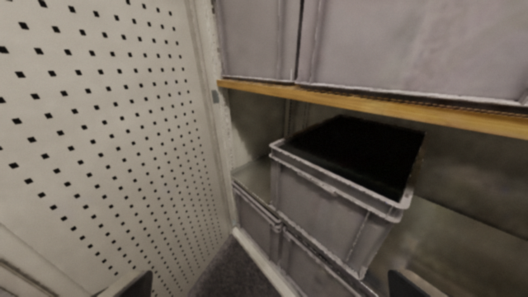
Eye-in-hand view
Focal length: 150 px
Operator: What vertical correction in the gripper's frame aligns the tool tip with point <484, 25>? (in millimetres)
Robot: 221 millimetres up
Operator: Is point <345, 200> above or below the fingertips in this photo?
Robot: above
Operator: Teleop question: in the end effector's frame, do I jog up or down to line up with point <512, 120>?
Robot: up
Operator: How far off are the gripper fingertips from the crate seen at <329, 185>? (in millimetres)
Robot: 410 millimetres
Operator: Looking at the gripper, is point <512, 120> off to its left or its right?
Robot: right
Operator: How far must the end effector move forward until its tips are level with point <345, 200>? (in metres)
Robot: 0.358 metres
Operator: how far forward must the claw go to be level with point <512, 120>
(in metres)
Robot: 0.114 metres
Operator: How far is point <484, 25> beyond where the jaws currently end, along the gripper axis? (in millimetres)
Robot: 99 millimetres
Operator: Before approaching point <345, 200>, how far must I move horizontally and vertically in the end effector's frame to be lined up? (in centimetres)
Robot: 21.7 centimetres right; 4.4 centimetres down
